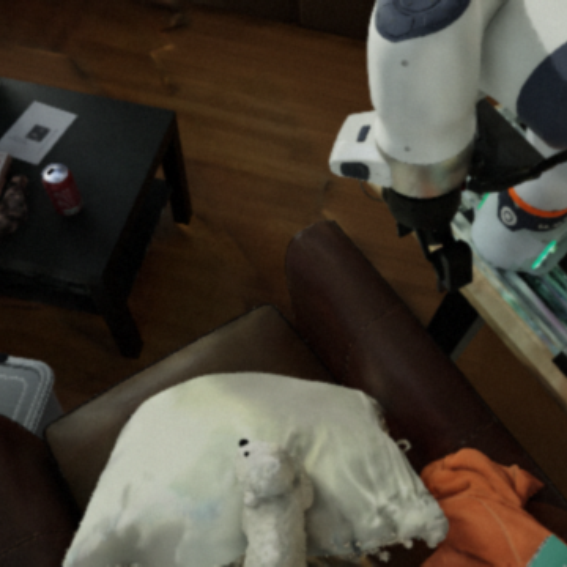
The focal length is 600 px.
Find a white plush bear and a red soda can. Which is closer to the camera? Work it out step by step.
White plush bear: at (277, 545), depth: about 68.9 cm
Red soda can: at (68, 199), depth: about 138.2 cm
Compare the depths: 68.9 < 138.2
Closer: white plush bear
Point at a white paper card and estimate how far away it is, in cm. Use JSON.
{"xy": [29, 140], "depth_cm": 154.4}
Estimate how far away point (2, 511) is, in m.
0.919
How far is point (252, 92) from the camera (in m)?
2.345
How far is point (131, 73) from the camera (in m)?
2.341
